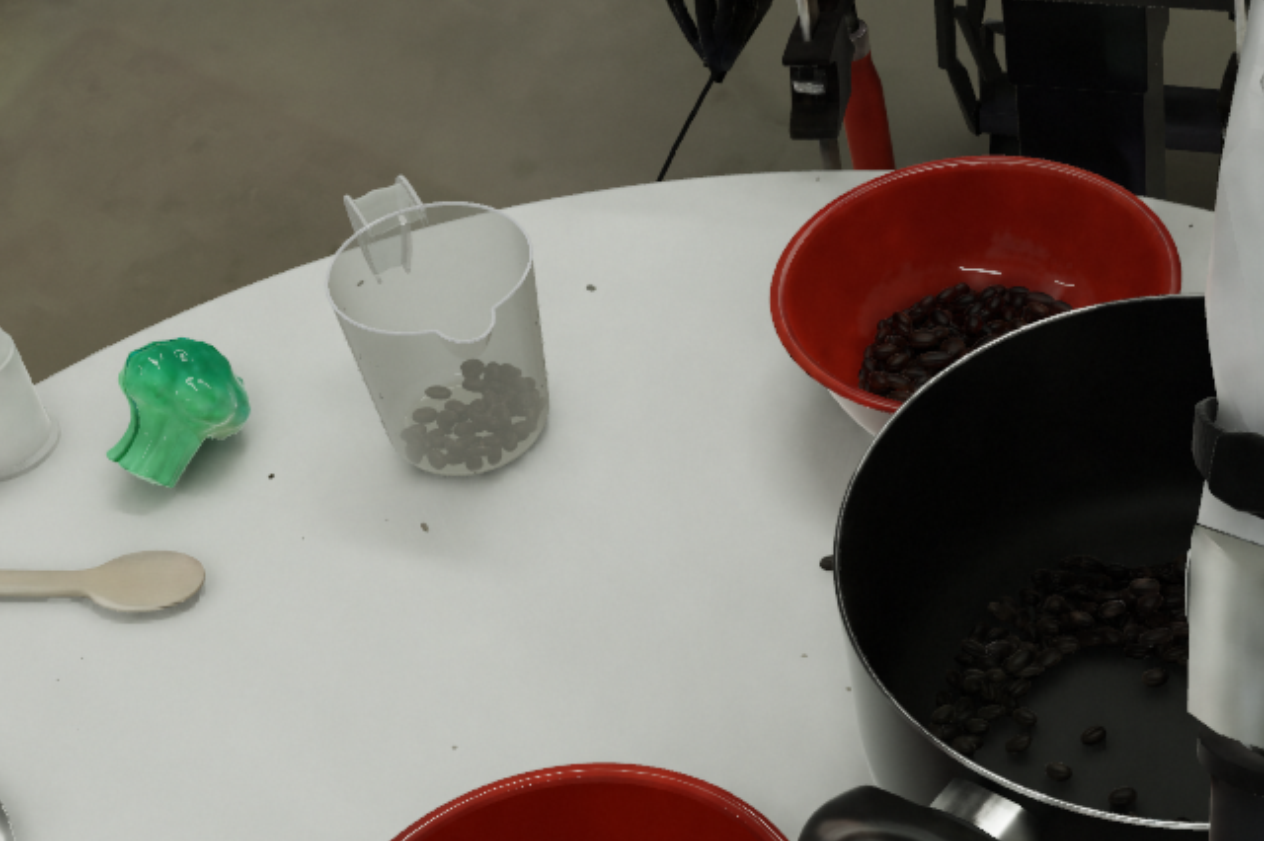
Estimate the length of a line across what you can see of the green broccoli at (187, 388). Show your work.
True size ≈ 5.4 cm
Endpoints: (182, 471), (191, 339)
Apparent size = sqrt((191 - 182)^2 + (471 - 339)^2) = 132 px
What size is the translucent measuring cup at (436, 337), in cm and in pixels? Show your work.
True size ≈ 11.1 cm
Endpoints: (420, 201), (453, 475)
Apparent size = sqrt((453 - 420)^2 + (475 - 201)^2) = 276 px
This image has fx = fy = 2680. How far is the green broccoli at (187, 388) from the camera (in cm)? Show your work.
Depth = focal length * true size / apparent size = 2680 * 5.4 / 132 = 109.6 cm
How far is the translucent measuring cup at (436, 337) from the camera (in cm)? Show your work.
Depth = focal length * true size / apparent size = 2680 * 11.1 / 276 = 107.8 cm
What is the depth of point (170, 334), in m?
1.168
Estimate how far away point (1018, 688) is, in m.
0.965
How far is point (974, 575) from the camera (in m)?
1.000
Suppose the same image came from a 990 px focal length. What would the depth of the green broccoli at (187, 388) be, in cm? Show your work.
Depth = focal length * true size / apparent size = 990 * 5.4 / 132 = 40.5 cm
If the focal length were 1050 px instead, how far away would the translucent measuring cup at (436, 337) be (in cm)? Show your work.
Depth = focal length * true size / apparent size = 1050 * 11.1 / 276 = 42.2 cm
